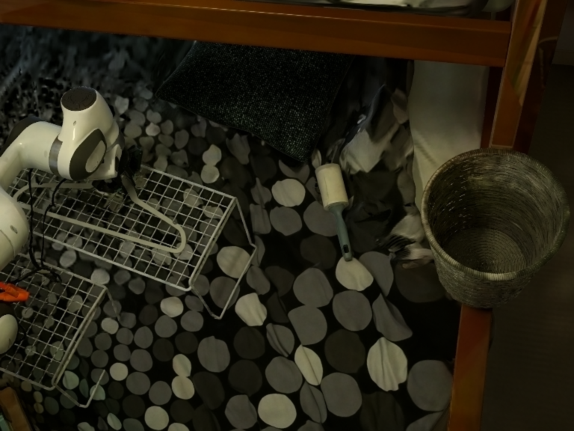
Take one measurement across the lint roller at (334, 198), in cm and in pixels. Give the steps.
Real size ≈ 23.6 cm
Edges: (326, 164), (349, 259)
Apparent size = √((349 − 326)² + (259 − 164)²) = 98 px
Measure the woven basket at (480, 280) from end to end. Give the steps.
Real size ≈ 29.3 cm
Edges: (438, 274), (541, 163)
Apparent size = √((541 − 438)² + (274 − 163)²) = 151 px
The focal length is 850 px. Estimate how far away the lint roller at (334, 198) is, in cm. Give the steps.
Distance from the camera = focal length × real size / apparent size = 850 × 23.6 / 98 = 204.7 cm
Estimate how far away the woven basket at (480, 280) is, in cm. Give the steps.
Distance from the camera = focal length × real size / apparent size = 850 × 29.3 / 151 = 164.9 cm
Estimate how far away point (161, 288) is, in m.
2.028
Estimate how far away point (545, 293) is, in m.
2.737
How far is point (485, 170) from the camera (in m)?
1.694
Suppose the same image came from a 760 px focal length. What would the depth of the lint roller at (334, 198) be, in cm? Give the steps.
Distance from the camera = focal length × real size / apparent size = 760 × 23.6 / 98 = 183.0 cm
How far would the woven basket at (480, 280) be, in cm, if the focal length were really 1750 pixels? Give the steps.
Distance from the camera = focal length × real size / apparent size = 1750 × 29.3 / 151 = 339.6 cm
